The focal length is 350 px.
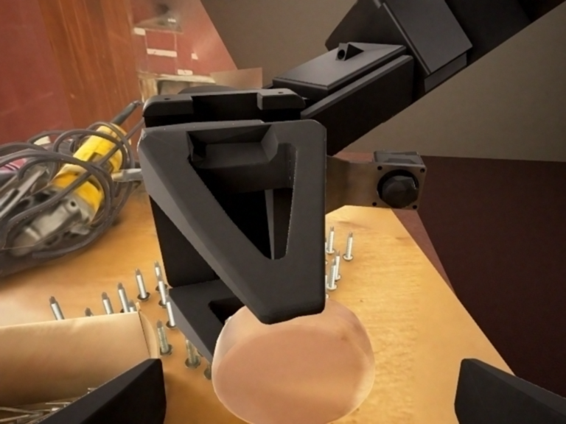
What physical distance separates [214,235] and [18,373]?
0.272 metres

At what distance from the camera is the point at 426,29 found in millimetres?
307

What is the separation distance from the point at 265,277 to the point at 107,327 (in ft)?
0.739

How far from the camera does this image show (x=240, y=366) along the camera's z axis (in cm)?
8.1

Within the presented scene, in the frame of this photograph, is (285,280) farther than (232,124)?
No

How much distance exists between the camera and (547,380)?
1112 mm

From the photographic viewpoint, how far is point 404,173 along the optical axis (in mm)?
180

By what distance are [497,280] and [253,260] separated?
1.752m

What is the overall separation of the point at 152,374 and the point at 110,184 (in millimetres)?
485

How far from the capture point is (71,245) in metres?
0.467

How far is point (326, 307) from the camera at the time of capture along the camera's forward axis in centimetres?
8.0

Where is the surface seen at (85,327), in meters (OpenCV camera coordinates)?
(-0.142, 0.084, 0.251)

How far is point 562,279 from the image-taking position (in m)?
1.541

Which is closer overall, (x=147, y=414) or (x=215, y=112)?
(x=147, y=414)

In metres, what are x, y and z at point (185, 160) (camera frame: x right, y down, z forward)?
(-0.031, -0.016, 0.109)

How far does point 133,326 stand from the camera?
25.9 cm

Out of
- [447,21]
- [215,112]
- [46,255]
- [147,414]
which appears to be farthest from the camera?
[46,255]
